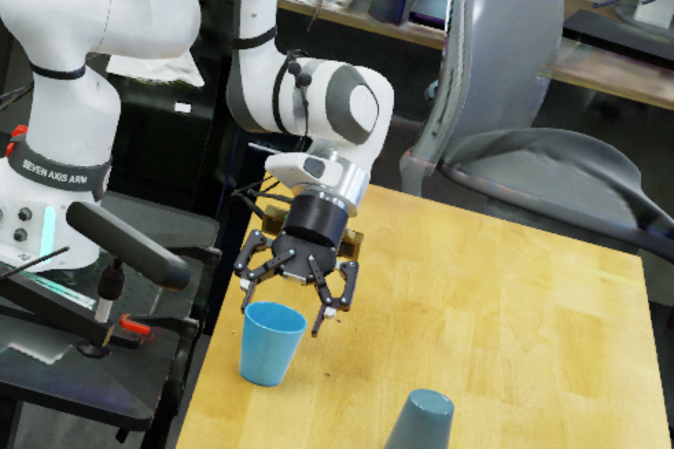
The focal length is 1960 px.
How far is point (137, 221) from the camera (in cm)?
282.3
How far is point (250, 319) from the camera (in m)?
2.350
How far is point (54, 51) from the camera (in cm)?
240.5
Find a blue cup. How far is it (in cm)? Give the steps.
Location: (268, 332)
Edge pixels: (248, 381), (281, 305)
Size in pixels = sqrt((281 - 248)^2 + (381 - 305)^2) = 83 px
Real size: about 10.4 cm
Distance = focal length * real size / size in pixels = 1960 * 10.4 / 83 = 245.6 cm
